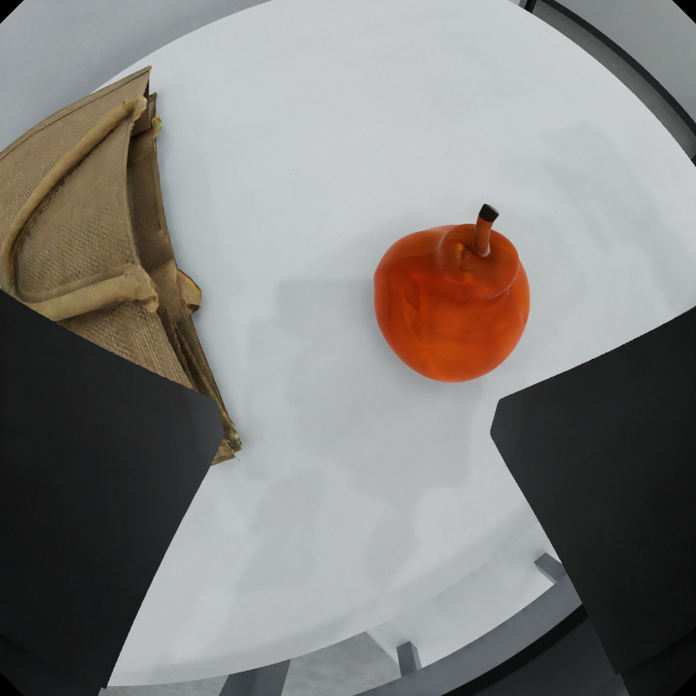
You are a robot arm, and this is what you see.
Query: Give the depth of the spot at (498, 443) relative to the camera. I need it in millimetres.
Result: about 76 millimetres
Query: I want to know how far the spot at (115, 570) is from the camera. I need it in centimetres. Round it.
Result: about 3 centimetres
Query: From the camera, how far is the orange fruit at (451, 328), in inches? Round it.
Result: about 5 inches
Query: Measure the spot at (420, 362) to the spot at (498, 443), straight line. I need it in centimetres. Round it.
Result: about 7 centimetres
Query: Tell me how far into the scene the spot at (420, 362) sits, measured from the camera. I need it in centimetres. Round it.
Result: about 15 centimetres
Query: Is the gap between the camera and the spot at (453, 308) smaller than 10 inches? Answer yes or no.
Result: yes
